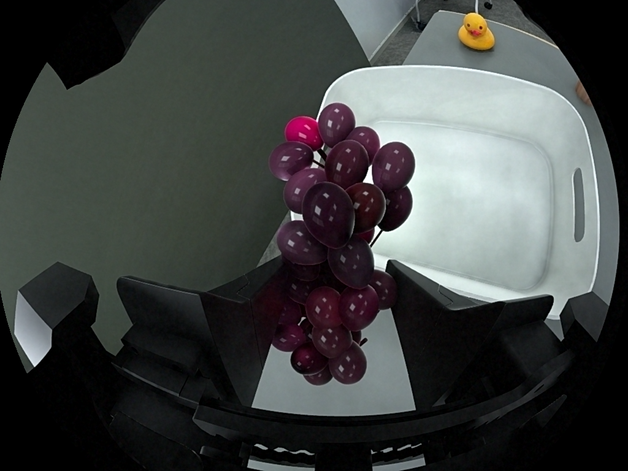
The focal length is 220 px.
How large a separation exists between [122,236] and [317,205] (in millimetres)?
965

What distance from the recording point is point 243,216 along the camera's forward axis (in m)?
1.091

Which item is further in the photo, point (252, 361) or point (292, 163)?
point (292, 163)

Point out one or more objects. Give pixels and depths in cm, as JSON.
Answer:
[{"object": "yellow rubber duck", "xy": [466, 40], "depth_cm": 18.8}, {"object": "dark purple grapes", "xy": [318, 284], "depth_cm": 9.8}]

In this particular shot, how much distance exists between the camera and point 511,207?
0.567ft

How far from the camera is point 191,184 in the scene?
0.790m

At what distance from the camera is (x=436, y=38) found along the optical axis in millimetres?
234

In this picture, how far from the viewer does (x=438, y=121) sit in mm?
224

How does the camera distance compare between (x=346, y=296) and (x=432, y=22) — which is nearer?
(x=346, y=296)

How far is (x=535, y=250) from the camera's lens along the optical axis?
0.151m

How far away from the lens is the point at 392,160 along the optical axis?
7.5cm

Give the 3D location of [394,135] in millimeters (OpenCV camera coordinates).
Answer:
(106, -132, 258)

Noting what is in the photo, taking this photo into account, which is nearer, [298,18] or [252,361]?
[252,361]

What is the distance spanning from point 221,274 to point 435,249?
1.201 metres

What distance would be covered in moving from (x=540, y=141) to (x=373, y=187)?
0.278 meters

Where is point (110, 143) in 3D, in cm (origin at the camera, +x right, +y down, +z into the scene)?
(-67.4, -30.3, 45.6)

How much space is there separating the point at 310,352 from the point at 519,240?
0.791 feet

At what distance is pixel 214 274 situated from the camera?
3.774ft
